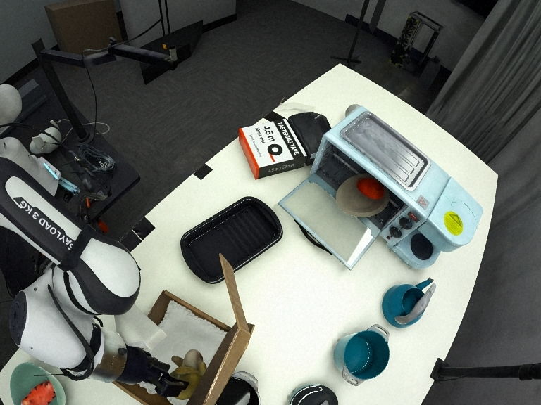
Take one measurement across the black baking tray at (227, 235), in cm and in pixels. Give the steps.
Actual size: about 25.9 cm
Opposite edges: (188, 267), (273, 210)
Size in pixels = sqrt((273 - 188)^2 + (267 - 210)^2) = 102 px
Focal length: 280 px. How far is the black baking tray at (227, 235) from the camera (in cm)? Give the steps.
Distance from the camera = focal length * actual size / size in pixels = 280 * 25.9 / 102 = 71.1 cm
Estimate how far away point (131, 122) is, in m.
1.865
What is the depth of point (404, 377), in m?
0.557
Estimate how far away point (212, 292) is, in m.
0.632
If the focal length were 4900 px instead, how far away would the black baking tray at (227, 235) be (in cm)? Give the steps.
Distance from the camera = focal length * actual size / size in pixels = 4900 * 25.9 / 102 = 1244.2 cm
